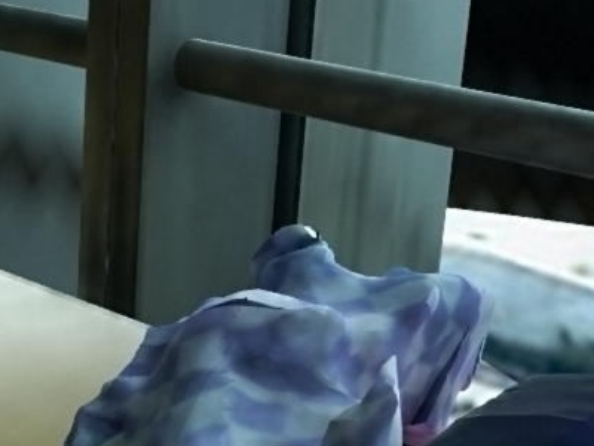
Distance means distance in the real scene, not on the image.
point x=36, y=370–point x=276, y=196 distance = 32.0 centimeters
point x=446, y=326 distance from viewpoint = 52.5 centimeters
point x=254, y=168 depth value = 96.1 centimeters
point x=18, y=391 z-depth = 70.3 centimeters
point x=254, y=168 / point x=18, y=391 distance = 32.1 centimeters
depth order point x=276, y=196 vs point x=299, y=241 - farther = point x=276, y=196
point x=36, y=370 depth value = 73.3 centimeters
